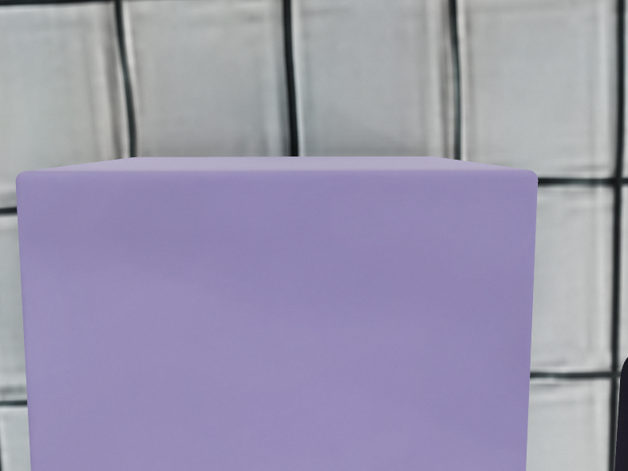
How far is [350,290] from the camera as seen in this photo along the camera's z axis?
93 mm

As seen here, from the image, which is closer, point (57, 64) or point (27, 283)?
point (27, 283)

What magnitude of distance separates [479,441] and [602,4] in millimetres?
108

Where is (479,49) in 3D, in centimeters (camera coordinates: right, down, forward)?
(3.7, -4.2, 15.6)

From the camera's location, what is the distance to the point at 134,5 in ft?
0.499

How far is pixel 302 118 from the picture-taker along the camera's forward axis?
0.514 ft

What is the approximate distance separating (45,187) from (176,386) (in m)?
0.032

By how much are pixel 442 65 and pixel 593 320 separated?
0.229 ft

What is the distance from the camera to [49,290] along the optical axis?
0.092 metres

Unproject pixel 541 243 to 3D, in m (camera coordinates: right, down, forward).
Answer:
(0.053, 0.002, 0.162)

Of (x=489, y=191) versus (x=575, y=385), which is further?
(x=575, y=385)

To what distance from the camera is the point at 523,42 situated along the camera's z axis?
0.511 feet

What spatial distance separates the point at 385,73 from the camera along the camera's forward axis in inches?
6.14

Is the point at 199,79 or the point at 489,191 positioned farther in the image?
the point at 199,79

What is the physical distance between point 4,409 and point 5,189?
0.174ft

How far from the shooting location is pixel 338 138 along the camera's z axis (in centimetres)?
15.8

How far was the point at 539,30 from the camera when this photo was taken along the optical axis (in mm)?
156

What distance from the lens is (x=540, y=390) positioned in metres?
0.168

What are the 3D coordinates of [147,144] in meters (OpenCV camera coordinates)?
(-0.038, -0.021, 0.156)

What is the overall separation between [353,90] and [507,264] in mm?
75

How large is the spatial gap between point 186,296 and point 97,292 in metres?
0.012
